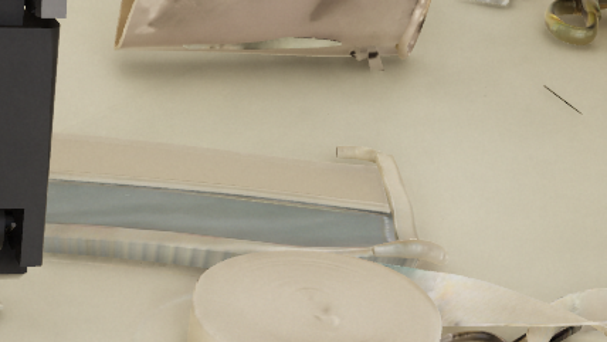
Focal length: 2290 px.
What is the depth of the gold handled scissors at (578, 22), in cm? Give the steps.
Actual size ≈ 3.0 cm
Endpoints: (544, 22), (598, 22)
Size in the image = 598 - 544 = 54 px
Distance from the camera = focal length * actual size / size in the image = 2290 * 3.0 / 54 = 127.2 cm
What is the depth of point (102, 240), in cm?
95.7
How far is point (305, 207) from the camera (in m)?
1.020
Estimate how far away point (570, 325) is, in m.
0.891
